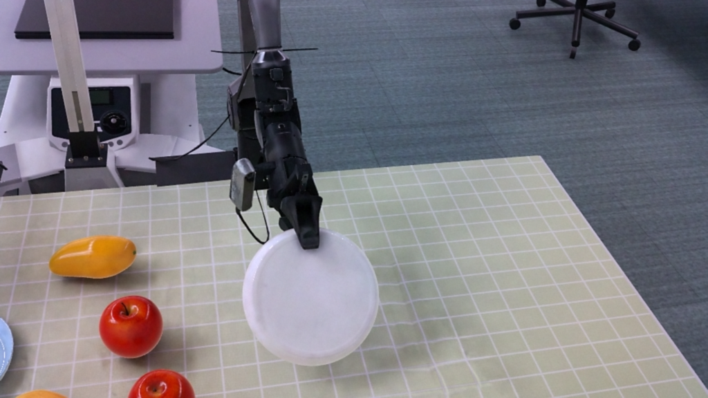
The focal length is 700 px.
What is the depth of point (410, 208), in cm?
122.1
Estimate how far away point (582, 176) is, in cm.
262.0
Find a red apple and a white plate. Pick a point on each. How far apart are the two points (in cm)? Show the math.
Red apple: pixel (126, 326), depth ~ 88.9 cm
White plate: pixel (343, 291), depth ~ 92.2 cm
Difference in the image plane ~ 27.7 cm
Depth difference = 92.2 - 88.9 = 3.3 cm
Total distance = sqrt(difference in the image plane**2 + depth difference**2) = sqrt(27.7**2 + 3.3**2) = 27.9 cm
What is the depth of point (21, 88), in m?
1.564
